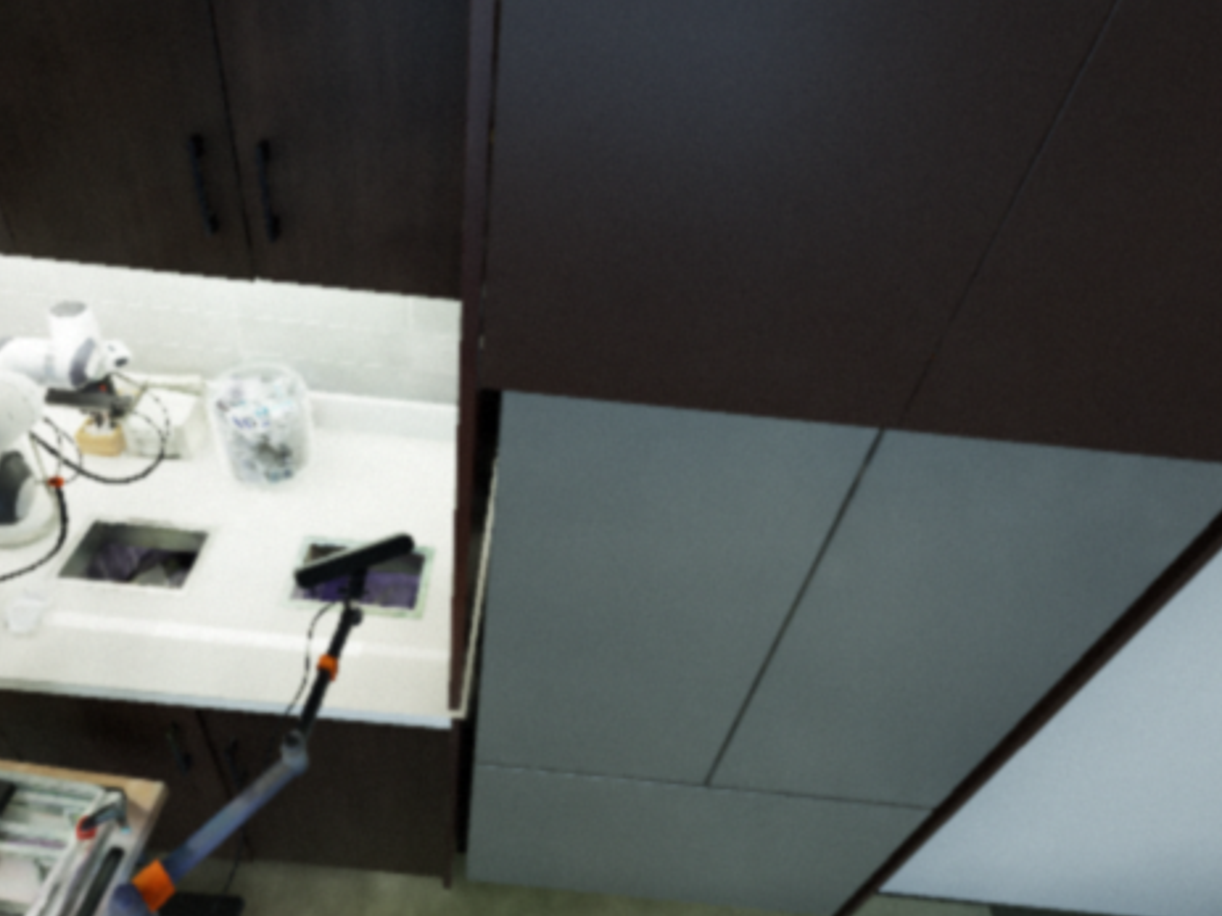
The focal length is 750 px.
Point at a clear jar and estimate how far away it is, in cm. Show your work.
Pixel: (257, 460)
Opposite edges: (248, 356), (275, 488)
Apparent size = sqrt((275 - 248)**2 + (488 - 356)**2) = 135 px
True size ~ 30.4 cm
Distance from the camera = focal length * true size / apparent size = 750 * 30.4 / 135 = 168.9 cm
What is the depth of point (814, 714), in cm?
129.4
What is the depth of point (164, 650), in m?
1.402
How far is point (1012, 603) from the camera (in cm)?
108.0
